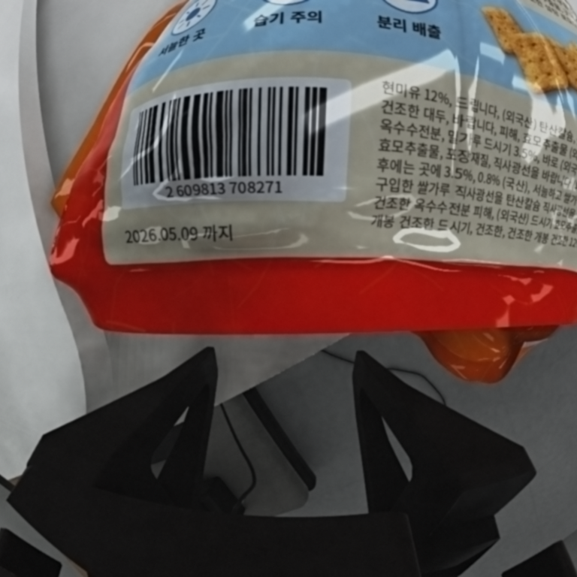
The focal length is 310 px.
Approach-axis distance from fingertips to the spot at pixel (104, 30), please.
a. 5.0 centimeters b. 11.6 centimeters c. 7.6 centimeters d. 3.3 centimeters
b
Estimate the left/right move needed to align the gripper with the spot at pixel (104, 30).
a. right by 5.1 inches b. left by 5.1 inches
b
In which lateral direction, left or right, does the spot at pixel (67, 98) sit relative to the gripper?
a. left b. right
a
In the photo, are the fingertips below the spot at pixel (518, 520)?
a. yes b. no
b
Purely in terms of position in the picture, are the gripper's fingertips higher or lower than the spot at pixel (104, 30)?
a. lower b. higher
a
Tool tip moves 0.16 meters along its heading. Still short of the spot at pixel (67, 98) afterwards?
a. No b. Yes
a
